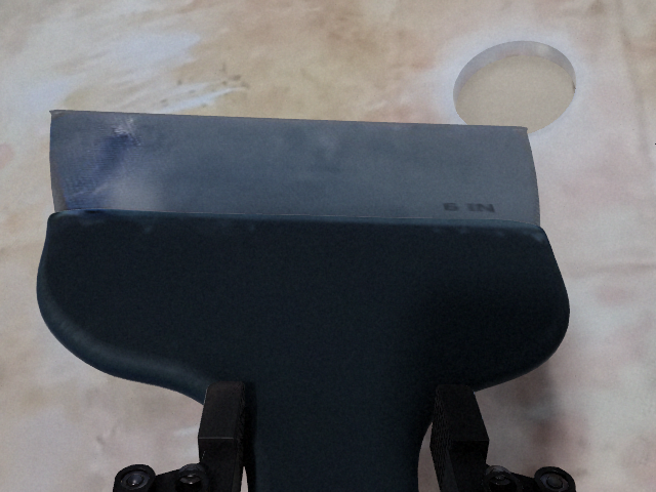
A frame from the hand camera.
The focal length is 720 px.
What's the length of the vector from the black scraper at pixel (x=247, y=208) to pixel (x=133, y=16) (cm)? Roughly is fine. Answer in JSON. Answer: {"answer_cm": 24}
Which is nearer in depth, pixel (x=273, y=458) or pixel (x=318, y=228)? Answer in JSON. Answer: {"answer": "pixel (x=273, y=458)"}
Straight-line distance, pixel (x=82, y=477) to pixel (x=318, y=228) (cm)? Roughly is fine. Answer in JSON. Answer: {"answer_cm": 16}
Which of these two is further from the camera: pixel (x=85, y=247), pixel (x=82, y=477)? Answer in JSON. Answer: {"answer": "pixel (x=82, y=477)"}
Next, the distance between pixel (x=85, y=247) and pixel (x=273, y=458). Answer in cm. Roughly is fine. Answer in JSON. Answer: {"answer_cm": 8}
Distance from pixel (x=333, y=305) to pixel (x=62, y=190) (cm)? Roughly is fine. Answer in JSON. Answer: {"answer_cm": 9}
